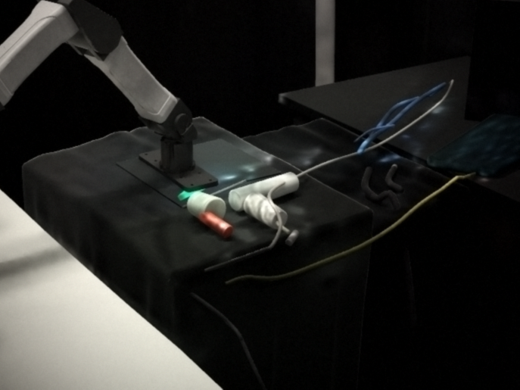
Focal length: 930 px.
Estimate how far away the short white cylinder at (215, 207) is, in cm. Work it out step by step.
Real span ~ 5.3 cm
Opposite edges: (204, 223), (222, 199)
Span in the image = sqrt((222 - 204)**2 + (223 - 199)**2) = 30 px
Depth = focal length * real span / span in the image = 930 * 5.3 / 30 = 164.3 cm
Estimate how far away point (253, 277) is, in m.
1.485
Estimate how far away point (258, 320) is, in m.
1.561
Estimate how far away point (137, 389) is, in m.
1.230
